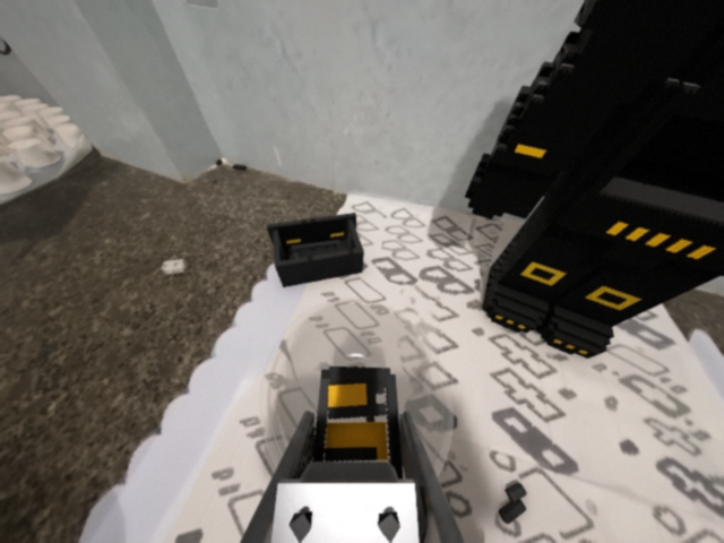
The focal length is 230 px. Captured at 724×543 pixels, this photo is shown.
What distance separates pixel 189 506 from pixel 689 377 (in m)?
0.506

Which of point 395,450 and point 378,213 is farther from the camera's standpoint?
point 378,213

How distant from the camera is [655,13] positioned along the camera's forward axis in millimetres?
112

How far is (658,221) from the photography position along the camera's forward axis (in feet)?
0.528

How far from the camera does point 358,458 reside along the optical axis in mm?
139

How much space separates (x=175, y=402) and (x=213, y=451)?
0.062m

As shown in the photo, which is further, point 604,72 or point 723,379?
point 723,379

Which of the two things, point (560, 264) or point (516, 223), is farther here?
point (516, 223)

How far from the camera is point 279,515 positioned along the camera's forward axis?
43 millimetres

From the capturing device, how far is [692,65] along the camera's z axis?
0.119 metres

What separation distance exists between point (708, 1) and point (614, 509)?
1.082 feet

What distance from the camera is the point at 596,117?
0.474ft

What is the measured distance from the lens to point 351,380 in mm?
163

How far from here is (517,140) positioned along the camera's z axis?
0.170 meters

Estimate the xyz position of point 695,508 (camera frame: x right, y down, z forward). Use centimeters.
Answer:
(27.4, 19.5, 18.7)

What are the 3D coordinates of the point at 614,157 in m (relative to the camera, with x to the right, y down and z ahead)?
(0.169, -0.076, 0.152)

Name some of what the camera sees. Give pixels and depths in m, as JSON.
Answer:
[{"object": "white scalloped sheet", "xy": [269, 306], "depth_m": 0.285}, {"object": "black box", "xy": [287, 273], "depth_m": 0.283}]

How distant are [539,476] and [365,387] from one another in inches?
7.10
